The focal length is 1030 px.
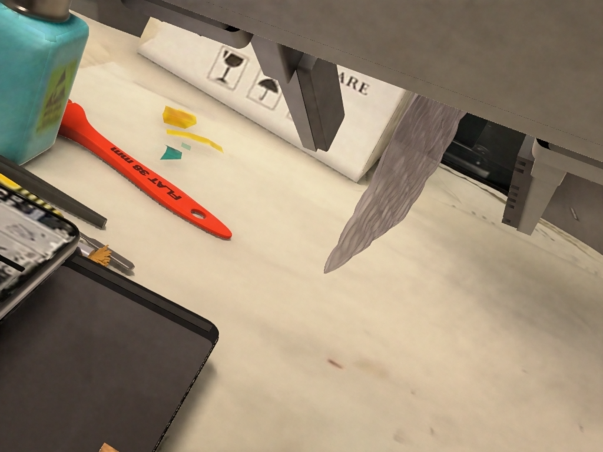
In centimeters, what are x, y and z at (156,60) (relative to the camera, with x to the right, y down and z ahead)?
(-10.1, -11.6, 72.0)

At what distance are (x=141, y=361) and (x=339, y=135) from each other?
32.9 centimetres

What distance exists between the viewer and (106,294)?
0.412m

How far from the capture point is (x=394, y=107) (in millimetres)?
665

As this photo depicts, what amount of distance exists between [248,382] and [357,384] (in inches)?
2.46

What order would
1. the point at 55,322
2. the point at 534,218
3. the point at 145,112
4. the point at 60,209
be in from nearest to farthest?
the point at 534,218 < the point at 55,322 < the point at 60,209 < the point at 145,112

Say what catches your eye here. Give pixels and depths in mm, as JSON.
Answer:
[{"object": "yellow tape scrap", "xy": [177, 120], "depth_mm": 641}, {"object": "red handled paintbrush", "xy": [76, 132], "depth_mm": 562}, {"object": "bubble wrap pouch", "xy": [378, 209], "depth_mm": 354}]

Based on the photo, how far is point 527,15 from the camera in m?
0.124

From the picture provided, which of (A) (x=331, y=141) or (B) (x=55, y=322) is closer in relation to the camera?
(A) (x=331, y=141)

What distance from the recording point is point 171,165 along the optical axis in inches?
23.41

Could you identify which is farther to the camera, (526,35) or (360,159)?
(360,159)

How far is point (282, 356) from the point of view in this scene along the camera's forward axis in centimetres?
47.5

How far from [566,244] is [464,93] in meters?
0.651

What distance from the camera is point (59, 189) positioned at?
51.6 cm

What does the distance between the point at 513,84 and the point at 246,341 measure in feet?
1.123

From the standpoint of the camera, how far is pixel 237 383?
441 millimetres

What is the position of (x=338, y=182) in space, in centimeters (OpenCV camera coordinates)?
(2.5, -2.9, 68.5)

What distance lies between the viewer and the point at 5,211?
1.292 feet
